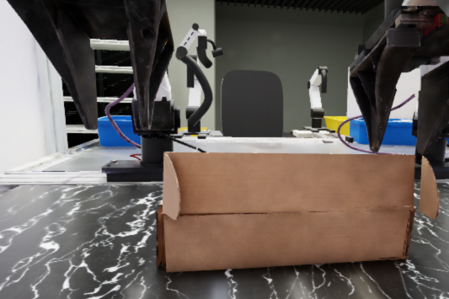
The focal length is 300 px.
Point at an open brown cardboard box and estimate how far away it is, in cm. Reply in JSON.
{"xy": [292, 189], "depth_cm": 29.8}
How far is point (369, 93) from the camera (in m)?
0.27
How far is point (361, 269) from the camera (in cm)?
30.6
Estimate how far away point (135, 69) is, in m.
0.21
